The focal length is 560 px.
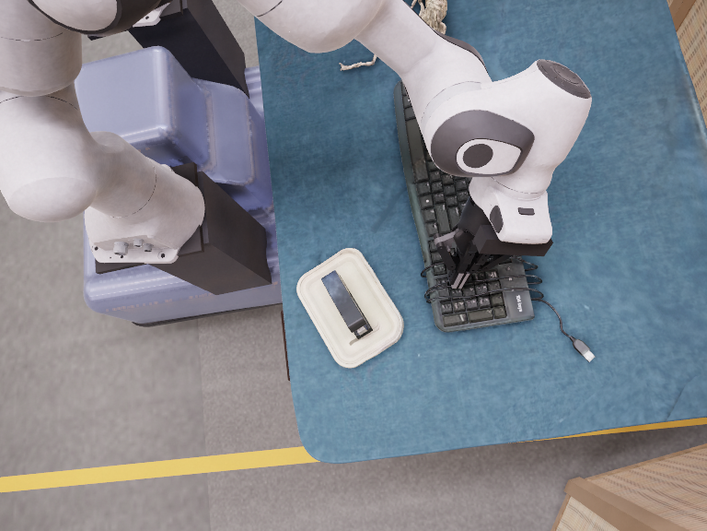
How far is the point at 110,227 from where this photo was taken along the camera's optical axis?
91.3cm

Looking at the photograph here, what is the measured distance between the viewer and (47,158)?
62.7cm

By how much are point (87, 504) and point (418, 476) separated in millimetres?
1004

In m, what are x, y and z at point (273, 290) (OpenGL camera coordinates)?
(-0.202, -0.064, -1.419)

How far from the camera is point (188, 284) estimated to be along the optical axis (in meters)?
1.36

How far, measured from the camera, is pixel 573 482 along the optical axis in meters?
1.42

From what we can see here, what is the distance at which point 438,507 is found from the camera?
1518 millimetres

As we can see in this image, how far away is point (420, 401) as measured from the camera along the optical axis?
858 millimetres

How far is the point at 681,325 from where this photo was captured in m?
0.82

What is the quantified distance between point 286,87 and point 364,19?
56.9 centimetres

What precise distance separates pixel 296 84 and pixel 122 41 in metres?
1.40

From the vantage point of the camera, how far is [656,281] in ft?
2.75

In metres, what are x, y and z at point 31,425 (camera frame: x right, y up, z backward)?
(-1.029, -0.511, -1.792)

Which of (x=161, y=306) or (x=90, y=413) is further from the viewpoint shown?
(x=90, y=413)

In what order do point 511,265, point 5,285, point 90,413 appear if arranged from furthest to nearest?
point 5,285 > point 90,413 > point 511,265

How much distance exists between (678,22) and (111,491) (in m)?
2.03

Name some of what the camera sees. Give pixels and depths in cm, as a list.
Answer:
- black keyboard cable (577, 347): 82.7 cm
- white plastic tray (335, 337): 90.2 cm
- black stapler (354, 320): 84.6 cm
